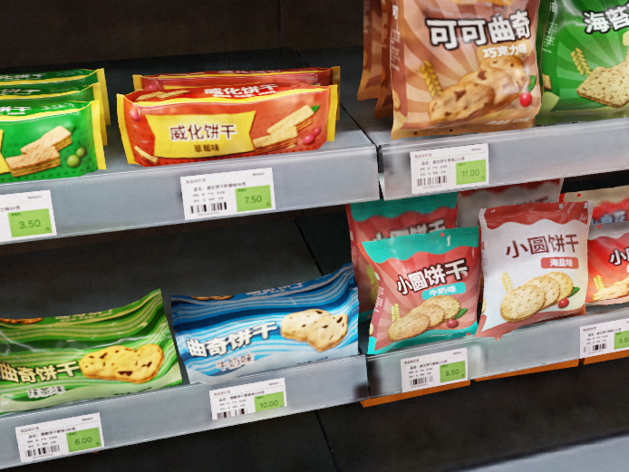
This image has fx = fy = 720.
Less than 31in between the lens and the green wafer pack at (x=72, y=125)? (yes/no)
Yes

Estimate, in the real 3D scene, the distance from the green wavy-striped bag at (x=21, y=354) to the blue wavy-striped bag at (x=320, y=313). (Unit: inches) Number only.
12.0

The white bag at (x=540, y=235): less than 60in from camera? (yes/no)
Yes

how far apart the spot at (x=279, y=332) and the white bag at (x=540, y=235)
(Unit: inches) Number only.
12.1

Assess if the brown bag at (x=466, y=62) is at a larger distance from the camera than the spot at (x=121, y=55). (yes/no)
No

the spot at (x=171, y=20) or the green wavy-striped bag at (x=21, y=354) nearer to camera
green wavy-striped bag at (x=21, y=354)

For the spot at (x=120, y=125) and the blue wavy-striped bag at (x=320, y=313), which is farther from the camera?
blue wavy-striped bag at (x=320, y=313)

